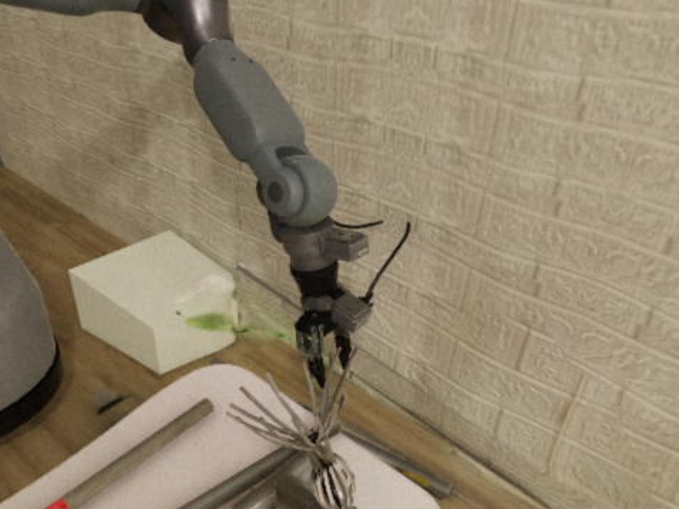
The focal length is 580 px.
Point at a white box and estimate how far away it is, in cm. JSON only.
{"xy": [171, 302], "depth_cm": 112.8}
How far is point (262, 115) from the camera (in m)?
0.753
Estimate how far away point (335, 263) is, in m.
0.799
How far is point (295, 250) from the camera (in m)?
0.770
